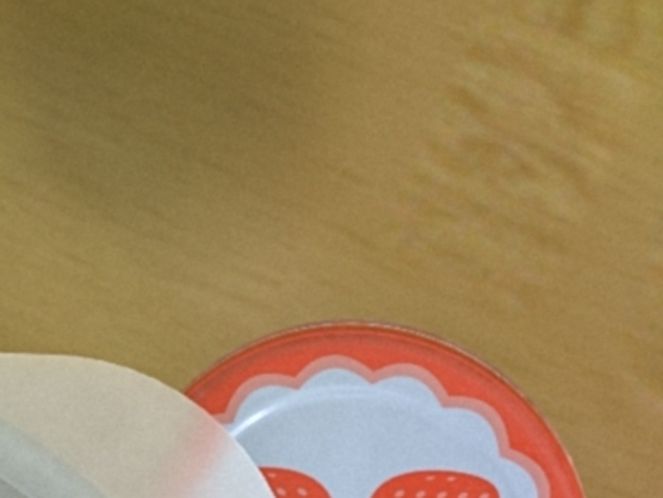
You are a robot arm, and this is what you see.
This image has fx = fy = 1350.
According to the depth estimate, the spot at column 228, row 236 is 0.319 m from the camera.
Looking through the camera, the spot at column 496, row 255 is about 0.316 m away.
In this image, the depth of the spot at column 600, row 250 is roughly 0.315 m.
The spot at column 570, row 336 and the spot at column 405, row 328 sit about 0.095 m from each other.
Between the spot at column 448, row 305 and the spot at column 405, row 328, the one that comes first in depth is the spot at column 405, row 328.
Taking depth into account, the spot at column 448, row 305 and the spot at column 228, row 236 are 0.054 m apart.
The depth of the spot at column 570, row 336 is 0.315 m.
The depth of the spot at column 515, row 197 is 0.315 m.
